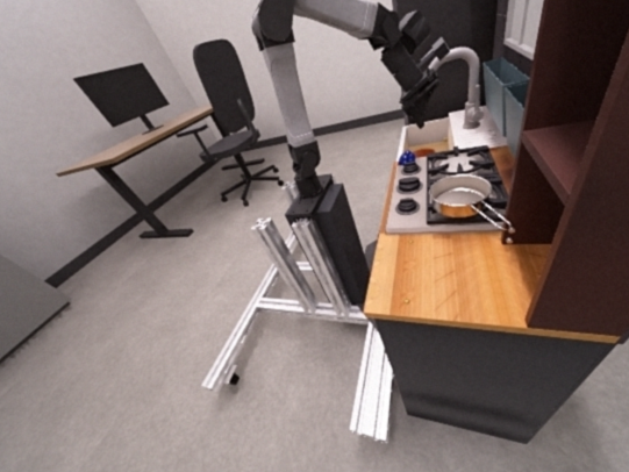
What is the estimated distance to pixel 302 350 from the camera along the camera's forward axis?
0.997m

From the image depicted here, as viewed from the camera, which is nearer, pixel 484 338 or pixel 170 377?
pixel 484 338

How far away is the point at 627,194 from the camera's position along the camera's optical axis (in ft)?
0.507

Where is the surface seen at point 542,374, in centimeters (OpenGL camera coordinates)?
(35.5, -21.4, -34.9)

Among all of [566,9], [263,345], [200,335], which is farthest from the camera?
[200,335]

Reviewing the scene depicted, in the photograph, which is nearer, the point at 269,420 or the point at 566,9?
the point at 566,9

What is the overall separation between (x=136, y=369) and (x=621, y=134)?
1654 mm

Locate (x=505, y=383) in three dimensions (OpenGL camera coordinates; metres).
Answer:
(0.338, -0.257, -0.402)

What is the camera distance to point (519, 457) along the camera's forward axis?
571 millimetres

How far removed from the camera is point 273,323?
1.148 metres

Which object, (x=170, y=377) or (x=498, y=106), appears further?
(x=170, y=377)

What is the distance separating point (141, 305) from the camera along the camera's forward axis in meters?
1.622

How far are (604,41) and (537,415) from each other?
0.617 metres

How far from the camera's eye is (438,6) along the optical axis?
687mm

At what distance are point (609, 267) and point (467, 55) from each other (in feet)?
2.224

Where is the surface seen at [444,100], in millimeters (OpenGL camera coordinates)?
(485, 497, -839)

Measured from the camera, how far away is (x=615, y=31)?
19.3 centimetres

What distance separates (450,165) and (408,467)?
796 millimetres

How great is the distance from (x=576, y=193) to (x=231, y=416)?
43.90 inches

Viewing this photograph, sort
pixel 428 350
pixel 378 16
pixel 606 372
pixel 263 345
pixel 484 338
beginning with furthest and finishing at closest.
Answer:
pixel 263 345
pixel 606 372
pixel 378 16
pixel 428 350
pixel 484 338

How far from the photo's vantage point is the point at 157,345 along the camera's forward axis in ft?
4.289

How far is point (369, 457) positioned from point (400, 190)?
744 millimetres

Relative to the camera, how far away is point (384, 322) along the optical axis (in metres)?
0.392
